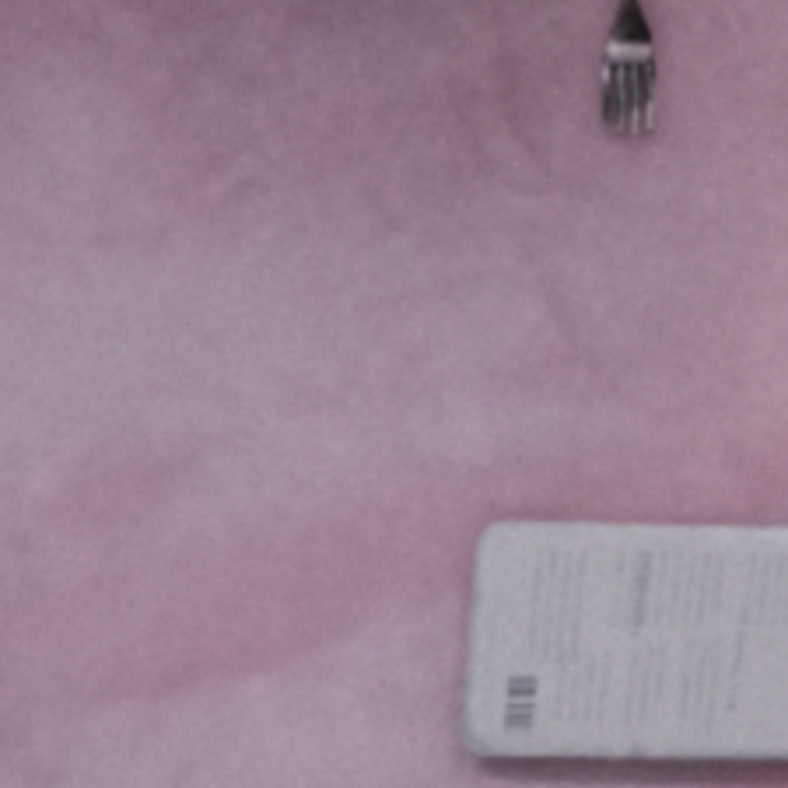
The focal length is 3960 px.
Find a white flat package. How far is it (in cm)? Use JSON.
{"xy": [558, 649], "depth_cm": 178.1}
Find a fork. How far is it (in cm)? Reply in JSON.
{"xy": [621, 57], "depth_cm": 187.9}
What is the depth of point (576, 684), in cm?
177.5
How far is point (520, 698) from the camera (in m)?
1.77
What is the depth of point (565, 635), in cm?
178.3
